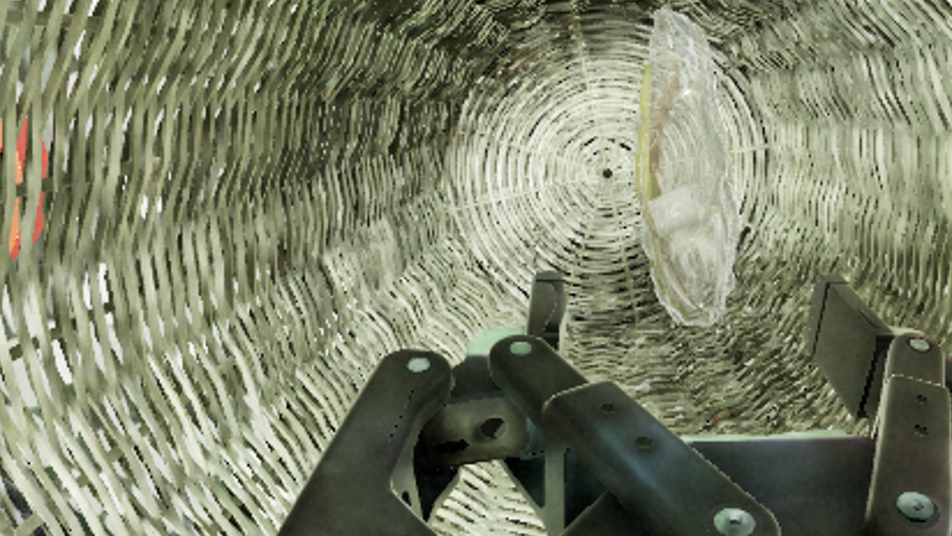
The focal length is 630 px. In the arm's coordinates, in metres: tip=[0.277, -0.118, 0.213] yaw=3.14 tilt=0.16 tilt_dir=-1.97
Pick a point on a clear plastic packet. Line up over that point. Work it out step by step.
Clear plastic packet: at (673, 218)
Going straight down, the gripper lands at: (605, 201)
Error right in the picture ≈ 0.028 m
Error up in the picture ≈ -0.002 m
Picture right, in the arm's axes = (cos(yaw), sin(yaw)) = (cos(3.14), sin(3.14)) = (-1.000, 0.002)
Picture up, in the arm's axes = (-sin(yaw), cos(yaw)) = (-0.002, -1.000)
Move = error right × picture right + error up × picture up = 0.028 × (-1.000, 0.002) + (-0.002) × (-0.002, -1.000) = (-0.028, 0.002) m
Goal = tip + move = (0.277, -0.118) + (-0.028, 0.002) = (0.249, -0.116) m
Length of the move = √((-0.028)² + 0.002²) = 0.028 m
Lined up before moving (within 0.02 m)? 0.028 ≥ 0.02, so no
